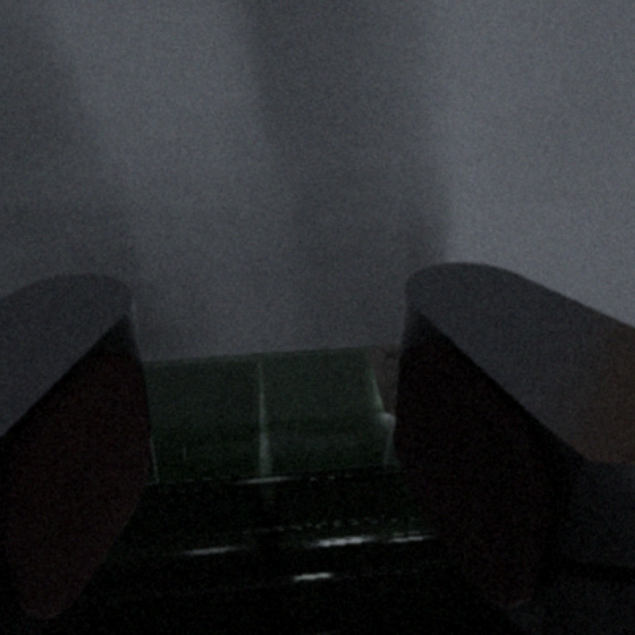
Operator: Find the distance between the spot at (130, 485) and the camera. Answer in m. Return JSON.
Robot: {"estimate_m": 0.106}
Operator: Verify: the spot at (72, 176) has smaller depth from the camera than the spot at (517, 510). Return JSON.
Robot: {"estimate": false}
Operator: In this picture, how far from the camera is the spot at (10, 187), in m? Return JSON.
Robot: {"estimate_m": 0.155}
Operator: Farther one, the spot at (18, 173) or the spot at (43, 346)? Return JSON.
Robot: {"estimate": "spot at (18, 173)"}
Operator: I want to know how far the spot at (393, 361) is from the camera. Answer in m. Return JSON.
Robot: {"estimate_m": 0.148}
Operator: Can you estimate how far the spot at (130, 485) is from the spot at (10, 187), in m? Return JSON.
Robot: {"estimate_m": 0.087}
